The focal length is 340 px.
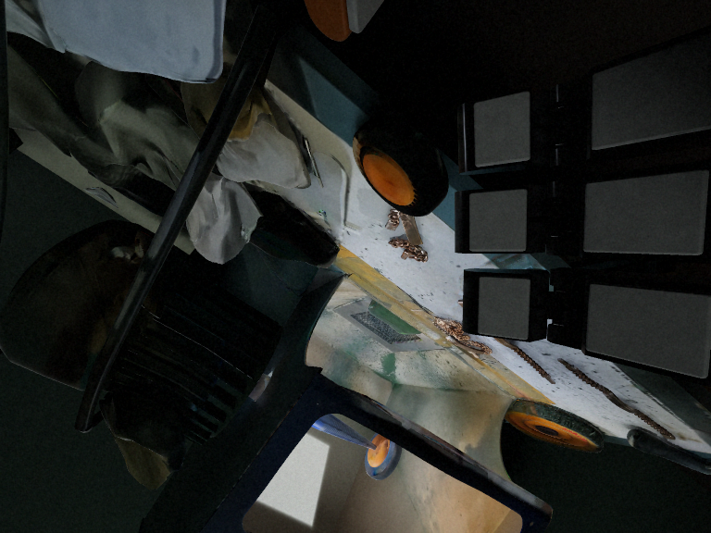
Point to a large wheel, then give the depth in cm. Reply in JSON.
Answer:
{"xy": [557, 428], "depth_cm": 52.6}

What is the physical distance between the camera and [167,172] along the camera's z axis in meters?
0.32

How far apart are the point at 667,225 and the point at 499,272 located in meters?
0.06

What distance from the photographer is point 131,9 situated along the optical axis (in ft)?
0.67

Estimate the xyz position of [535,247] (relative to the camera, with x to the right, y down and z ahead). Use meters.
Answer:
(0.077, -0.008, 0.147)

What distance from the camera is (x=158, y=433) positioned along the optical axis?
13.06 inches

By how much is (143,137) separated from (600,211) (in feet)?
1.09

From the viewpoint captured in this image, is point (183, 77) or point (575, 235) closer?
point (575, 235)

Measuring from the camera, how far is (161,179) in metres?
0.33

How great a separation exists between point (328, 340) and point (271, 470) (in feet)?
1.54

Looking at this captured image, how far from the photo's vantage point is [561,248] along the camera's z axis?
0.14 meters

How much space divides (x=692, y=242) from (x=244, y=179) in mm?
274

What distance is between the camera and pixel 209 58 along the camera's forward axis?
0.20 metres

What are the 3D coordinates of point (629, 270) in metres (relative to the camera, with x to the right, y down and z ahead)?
(0.483, 0.007, 0.605)

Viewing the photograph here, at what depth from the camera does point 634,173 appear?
0.12 meters

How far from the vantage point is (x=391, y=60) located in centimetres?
42.0

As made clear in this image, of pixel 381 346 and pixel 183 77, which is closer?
pixel 183 77

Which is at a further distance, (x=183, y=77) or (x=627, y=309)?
(x=183, y=77)
